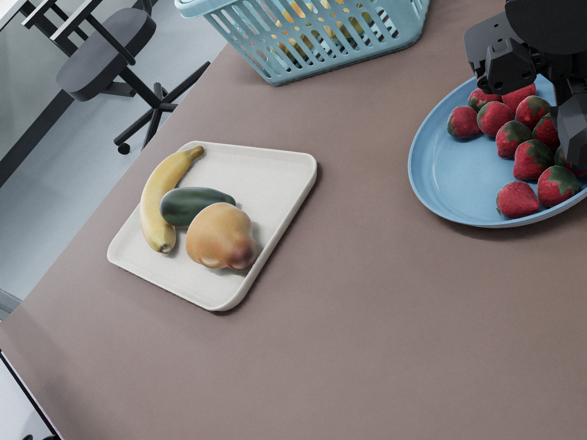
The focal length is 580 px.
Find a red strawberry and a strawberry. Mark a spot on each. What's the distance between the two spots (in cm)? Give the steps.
Red strawberry: at (513, 194), depth ≈ 47.5 cm
Strawberry: at (466, 119), depth ≈ 56.2 cm
Gap across the image ≈ 7.8 cm
Depth gap = 56.2 − 47.5 = 8.7 cm
Total distance = √(gap across the image² + depth gap²) = √(7.8² + 8.7²) = 11.7 cm
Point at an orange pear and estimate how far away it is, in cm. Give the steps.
Position in the image: (229, 237)
Edge pixels: (220, 268), (225, 202)
Apparent size = √((225 − 220)² + (268 − 202)²) = 66 px
Physical size ≈ 7.7 cm
Distance = focal length × physical size / apparent size = 580 × 7.7 / 66 = 67.7 cm
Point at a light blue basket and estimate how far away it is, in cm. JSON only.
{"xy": [401, 10], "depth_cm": 69.6}
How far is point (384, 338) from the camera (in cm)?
51.1
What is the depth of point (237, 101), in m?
0.91
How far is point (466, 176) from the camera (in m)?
0.55
